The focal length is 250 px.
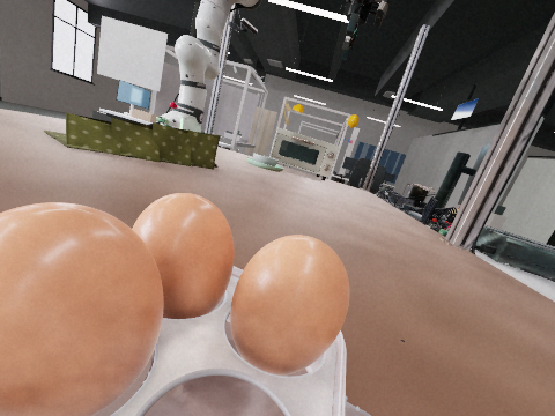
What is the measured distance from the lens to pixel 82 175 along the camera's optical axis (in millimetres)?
322

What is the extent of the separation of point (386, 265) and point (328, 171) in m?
1.184

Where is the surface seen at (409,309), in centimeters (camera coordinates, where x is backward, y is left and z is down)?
(-21.4, -11.6, 9.0)

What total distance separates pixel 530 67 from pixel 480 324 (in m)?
0.588

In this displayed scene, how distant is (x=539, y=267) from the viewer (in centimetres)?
54.9

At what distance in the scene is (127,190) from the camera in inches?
12.38

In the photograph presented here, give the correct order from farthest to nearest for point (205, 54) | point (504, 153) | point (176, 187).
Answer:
1. point (205, 54)
2. point (504, 153)
3. point (176, 187)

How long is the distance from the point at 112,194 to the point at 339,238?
29.6 cm

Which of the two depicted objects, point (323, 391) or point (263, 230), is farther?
point (263, 230)

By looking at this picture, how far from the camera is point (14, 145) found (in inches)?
14.52

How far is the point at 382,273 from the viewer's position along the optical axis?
0.921 ft

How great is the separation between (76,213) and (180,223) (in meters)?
0.037

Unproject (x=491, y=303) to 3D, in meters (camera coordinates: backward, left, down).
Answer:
(-0.286, -0.250, 0.113)

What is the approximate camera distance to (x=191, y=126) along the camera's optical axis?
1.129m

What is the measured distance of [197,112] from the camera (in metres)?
1.127

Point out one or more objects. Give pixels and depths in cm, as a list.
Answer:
- brown egg [65, 353]: 4.4 cm
- green polka-dot cloth [91, 136]: 48.5 cm
- white toaster oven [308, 156]: 143.5 cm

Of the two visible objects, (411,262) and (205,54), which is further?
(205,54)

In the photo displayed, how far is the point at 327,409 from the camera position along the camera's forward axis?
0.072 metres
